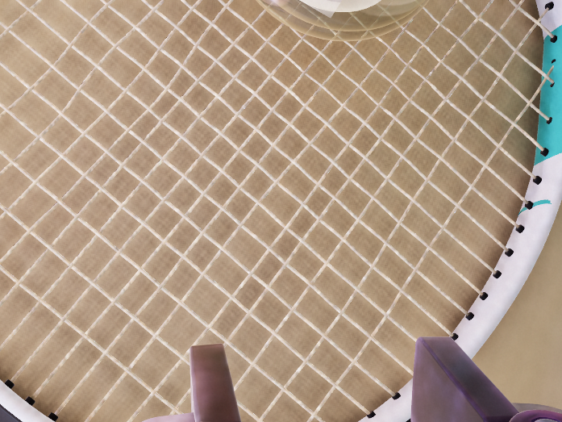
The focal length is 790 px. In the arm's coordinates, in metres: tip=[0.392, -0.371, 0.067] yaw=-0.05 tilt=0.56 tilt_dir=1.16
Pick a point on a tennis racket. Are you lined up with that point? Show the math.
Tennis racket: pixel (560, 52)
Going straight down, the gripper lands at: (164, 402)
Gap right in the image ≈ 0.192 m
Gap up in the image ≈ 0.158 m
Image right, in the arm's axes = (cos(yaw), sin(yaw)) = (cos(-0.05), sin(-0.05)) = (0.999, -0.050)
Image up, in the arm's axes = (-sin(yaw), cos(yaw)) = (0.050, 0.999)
Move = gap right × image right + gap up × image up = 0.192 × (0.999, -0.050) + 0.158 × (0.050, 0.999) = (0.200, 0.148) m
Goal = tip + move = (0.392, -0.371) + (0.200, 0.148) = (0.592, -0.223) m
Length of the move = √(0.200² + 0.148²) = 0.249 m
Lined up (within 0.02 m)? 0.249 ≥ 0.02, so no
